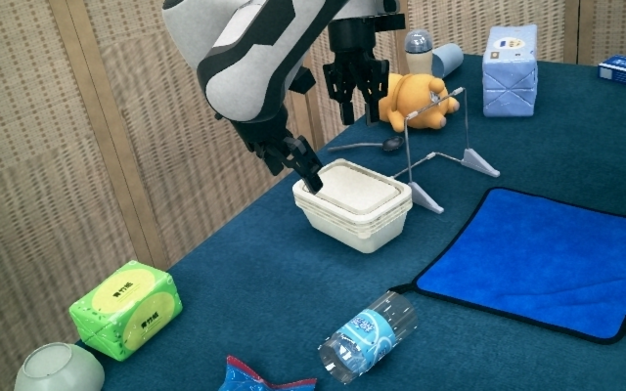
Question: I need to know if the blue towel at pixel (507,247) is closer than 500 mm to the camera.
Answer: No.

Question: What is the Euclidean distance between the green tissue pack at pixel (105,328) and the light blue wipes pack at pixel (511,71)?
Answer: 880 mm.

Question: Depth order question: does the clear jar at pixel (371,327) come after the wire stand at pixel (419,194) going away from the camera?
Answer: No.

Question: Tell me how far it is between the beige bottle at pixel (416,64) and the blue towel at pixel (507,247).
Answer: 589 mm.

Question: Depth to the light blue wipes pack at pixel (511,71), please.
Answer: 1368 mm.

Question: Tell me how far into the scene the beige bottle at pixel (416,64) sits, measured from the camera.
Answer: 1520 mm.

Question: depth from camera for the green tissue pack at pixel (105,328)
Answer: 949 mm.

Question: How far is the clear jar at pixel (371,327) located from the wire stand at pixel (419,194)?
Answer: 368 mm.

